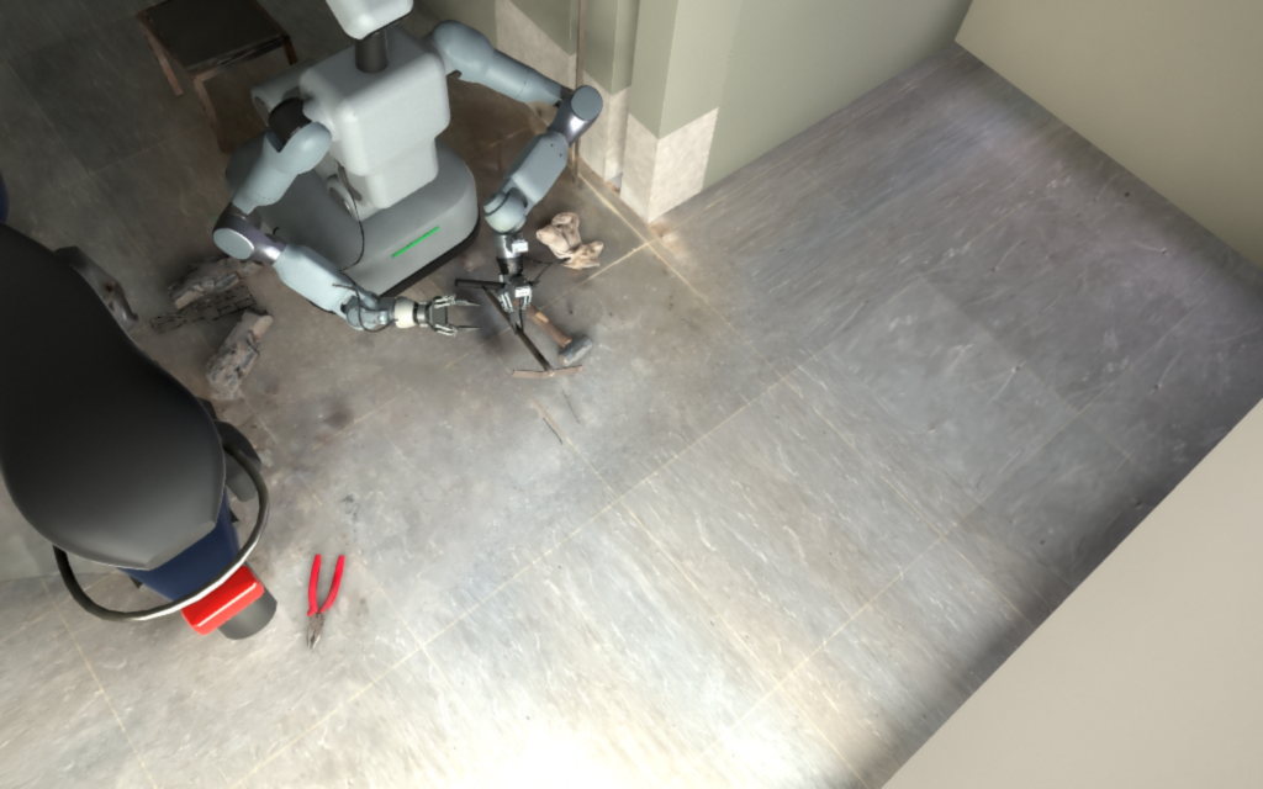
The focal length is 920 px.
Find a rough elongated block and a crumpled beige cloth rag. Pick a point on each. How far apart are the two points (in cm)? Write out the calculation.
Rough elongated block: pixel (238, 364), depth ≈ 250.5 cm
Crumpled beige cloth rag: pixel (586, 254), depth ≈ 281.4 cm
Difference in the image plane ≈ 99.5 cm
Depth difference = 281.4 - 250.5 = 30.9 cm
Distance = sqrt(difference in the image plane^2 + depth difference^2) = sqrt(99.5^2 + 30.9^2) = 104.2 cm
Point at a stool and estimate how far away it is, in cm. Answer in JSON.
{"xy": [205, 25], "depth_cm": 277.3}
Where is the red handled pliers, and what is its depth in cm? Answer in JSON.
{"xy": [312, 587], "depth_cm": 224.1}
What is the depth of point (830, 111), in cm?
322.2
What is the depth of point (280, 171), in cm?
205.6
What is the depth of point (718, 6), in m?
2.339
